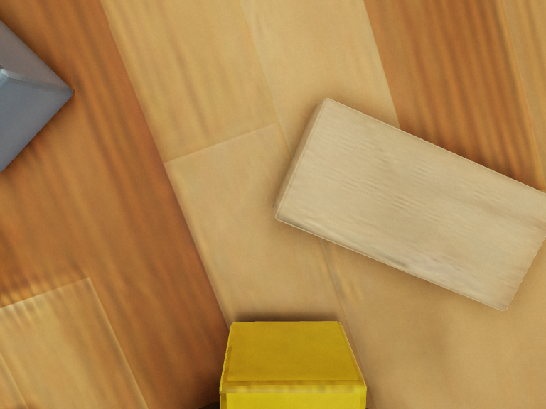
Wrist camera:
The depth at the rectangular wooden block near <466, 215> is 9.4cm.
From where the picture was taken, point <161, 375> is about 11.4cm away.
From point <286, 251> to the rectangular wooden block near <466, 215> it is 4.4cm.
Measured from the camera, point <321, 265> is 11.1cm away.
